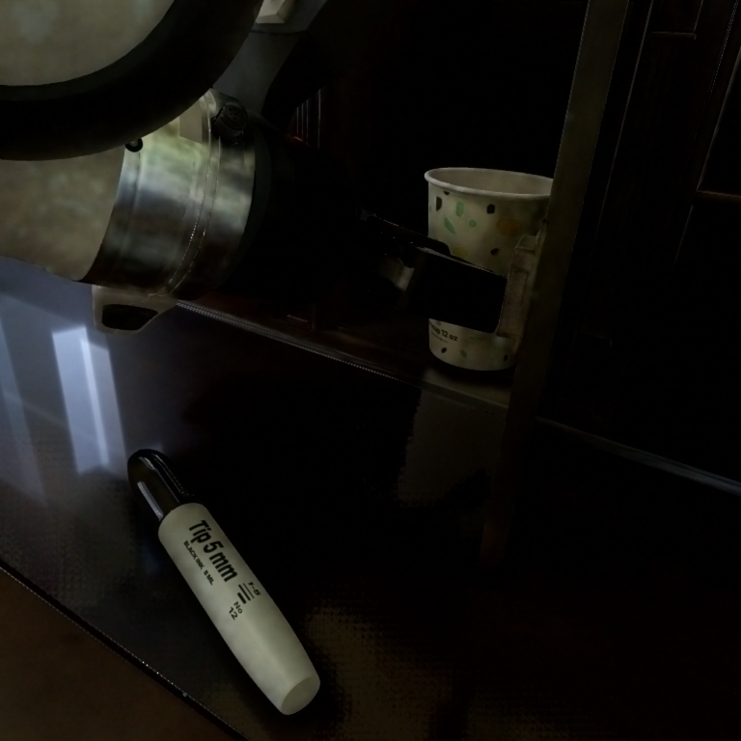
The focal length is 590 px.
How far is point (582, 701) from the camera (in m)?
0.19
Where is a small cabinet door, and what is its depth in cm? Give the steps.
Location: (551, 262)
Edge pixels: (508, 275), (564, 287)
Size in pixels = √((564 − 508)² + (287 − 275)²) = 57 px
Real size ≈ 1.6 cm
Distance from the camera = focal length × real size / size in pixels = 590 × 1.6 / 57 = 16.6 cm
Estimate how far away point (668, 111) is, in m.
0.27
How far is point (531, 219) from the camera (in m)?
0.32
